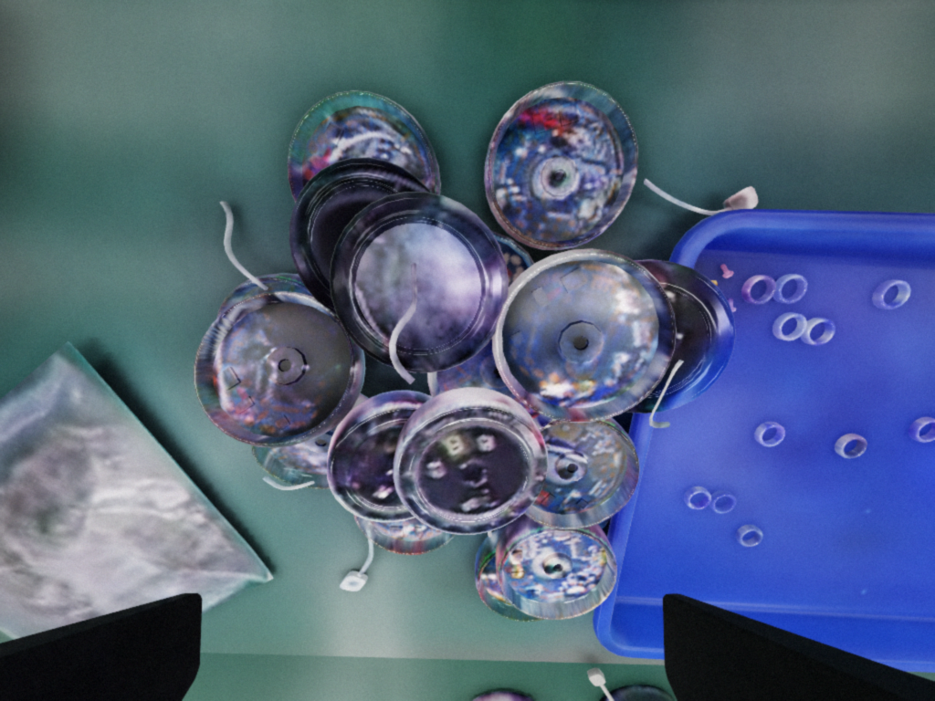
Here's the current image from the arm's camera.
[INFO] horizontal and vertical fingertip correction for the point at (302, 105) (inches): left: 2.6, up: 6.4
[INFO] the point at (612, 483) depth from viewpoint (inches): 6.6
[INFO] forward distance from the fingertips along the tool axis to the point at (312, 559) (inches): 6.6
[INFO] the point at (612, 483) lateral offset from jaws (inches): right: 3.1
[INFO] required lateral move for the point at (312, 559): left
